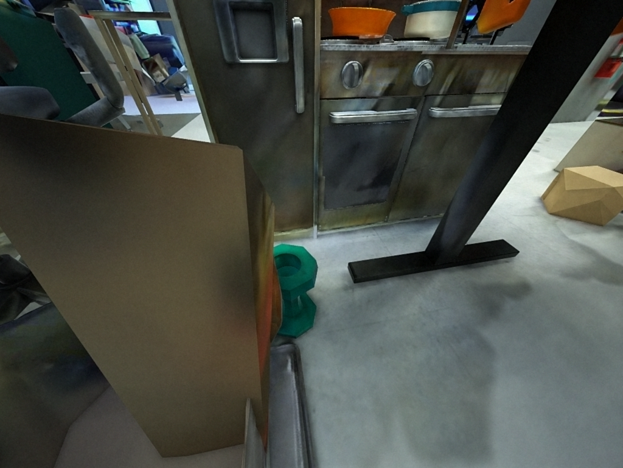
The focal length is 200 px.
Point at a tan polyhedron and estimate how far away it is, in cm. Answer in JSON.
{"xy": [597, 193], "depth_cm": 79.4}
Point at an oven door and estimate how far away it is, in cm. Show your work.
Position in the image: (353, 171)
Opposite edges: (369, 222), (372, 98)
Size in the image = sqrt((372 - 369)**2 + (222 - 98)**2) = 124 px
Physical size ~ 42.6 cm
Depth = focal length * physical size / size in the image = 200 * 42.6 / 124 = 68.7 cm
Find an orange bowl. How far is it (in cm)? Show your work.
Position in the image: (345, 20)
Opposite edges: (332, 22), (389, 22)
Size in the image = 389 - 332 = 57 px
Physical size ~ 13.4 cm
Depth = focal length * physical size / size in the image = 200 * 13.4 / 57 = 47.0 cm
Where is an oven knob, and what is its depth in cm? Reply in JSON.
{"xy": [350, 69], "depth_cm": 46.8}
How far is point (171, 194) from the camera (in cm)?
10.0
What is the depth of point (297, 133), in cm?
54.6
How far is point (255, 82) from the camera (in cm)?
45.8
